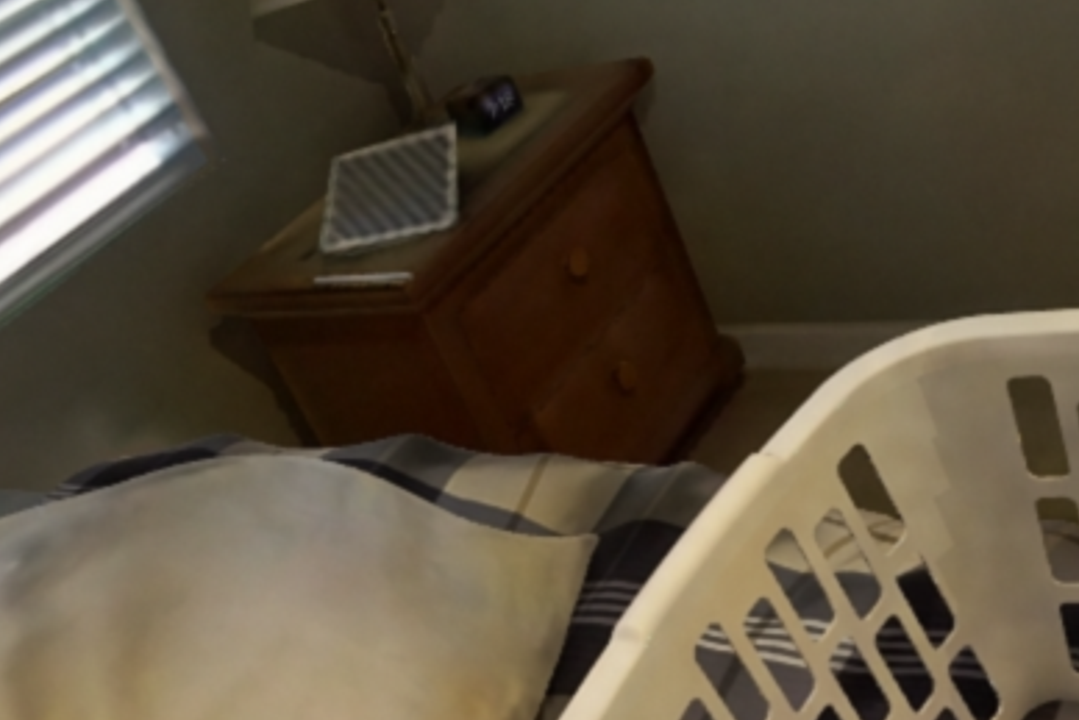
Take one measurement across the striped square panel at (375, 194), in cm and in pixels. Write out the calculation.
True size ≈ 19.2 cm
Edges: (325, 208), (455, 173)
Size in pixels = √((455 − 325)² + (208 − 173)²) = 135 px
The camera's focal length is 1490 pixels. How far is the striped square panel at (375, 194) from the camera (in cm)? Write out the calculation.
Distance = focal length × true size / size in pixels = 1490 × 19.2 / 135 = 211.9 cm
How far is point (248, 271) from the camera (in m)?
2.173
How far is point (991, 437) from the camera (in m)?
0.782
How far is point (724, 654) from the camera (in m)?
0.990
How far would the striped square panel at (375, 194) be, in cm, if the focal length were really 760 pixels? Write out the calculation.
Distance = focal length × true size / size in pixels = 760 × 19.2 / 135 = 108.1 cm
